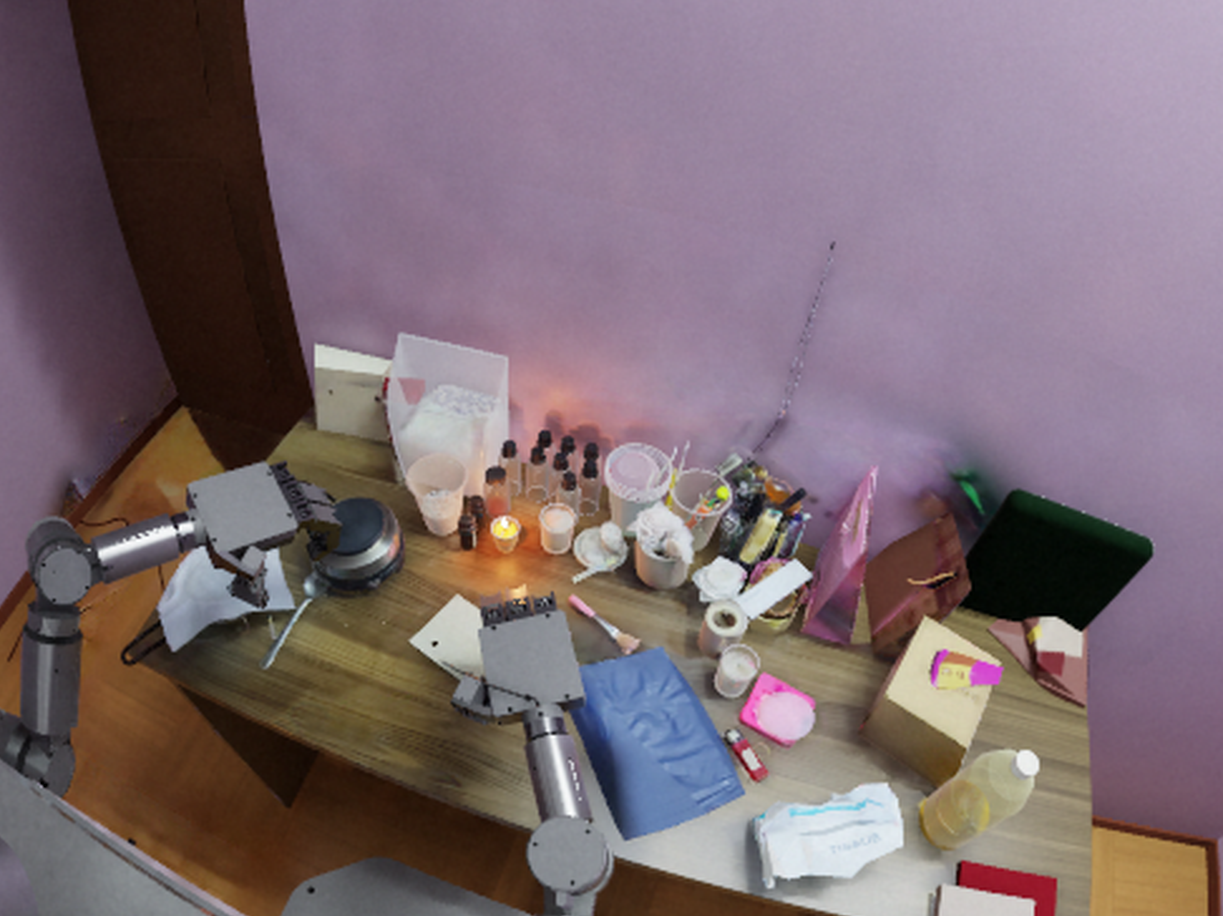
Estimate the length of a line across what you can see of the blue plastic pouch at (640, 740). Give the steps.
Actual size ≈ 17.3 cm
Edge pixels: (589, 762), (707, 714)
Size in pixels = √((707 − 589)² + (762 − 714)²) = 127 px
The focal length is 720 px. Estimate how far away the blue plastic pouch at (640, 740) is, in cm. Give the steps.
Depth = focal length × actual size / size in pixels = 720 × 17.3 / 127 = 98.1 cm
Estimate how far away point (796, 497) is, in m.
1.031
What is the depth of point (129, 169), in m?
1.501
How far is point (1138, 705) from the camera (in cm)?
122.8
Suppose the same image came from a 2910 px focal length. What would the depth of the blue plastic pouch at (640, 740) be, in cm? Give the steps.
Depth = focal length × actual size / size in pixels = 2910 × 17.3 / 127 = 396.4 cm
